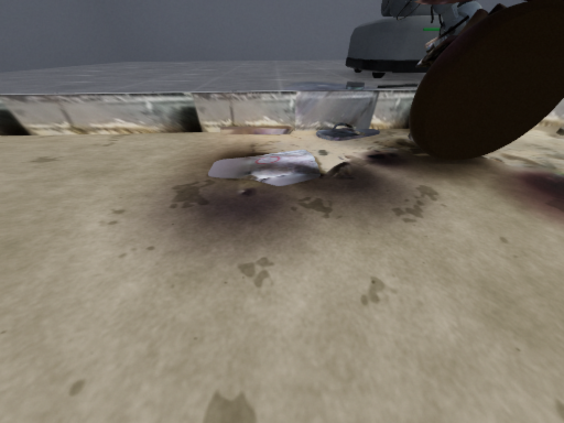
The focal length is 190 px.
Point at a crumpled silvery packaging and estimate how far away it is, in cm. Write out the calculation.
Pixel: (286, 163)
Edge pixels: (216, 177), (316, 164)
Size in the image = √((316 - 216)² + (177 - 164)²) = 101 px
Physical size ≈ 32.7 cm
Depth = focal length × physical size / size in the image = 190 × 32.7 / 101 = 61.5 cm
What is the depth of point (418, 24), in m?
0.910
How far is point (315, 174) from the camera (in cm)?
58.9
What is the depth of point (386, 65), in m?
1.011
